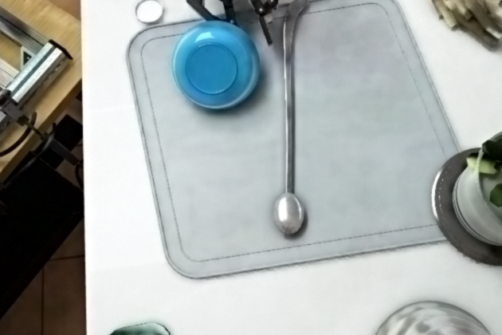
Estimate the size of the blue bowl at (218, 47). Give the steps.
Actual size ≈ 11.4 cm
Opposite edges: (215, 20), (215, 109)
Apparent size = 109 − 20 = 89 px
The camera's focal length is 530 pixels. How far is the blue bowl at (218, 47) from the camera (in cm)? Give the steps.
Distance from the camera = focal length × actual size / apparent size = 530 × 11.4 / 89 = 67.9 cm
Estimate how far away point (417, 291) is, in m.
0.625
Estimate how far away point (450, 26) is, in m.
0.731
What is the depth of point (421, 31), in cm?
74.0
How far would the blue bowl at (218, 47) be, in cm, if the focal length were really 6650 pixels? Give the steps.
Distance from the camera = focal length × actual size / apparent size = 6650 × 11.4 / 89 = 851.8 cm
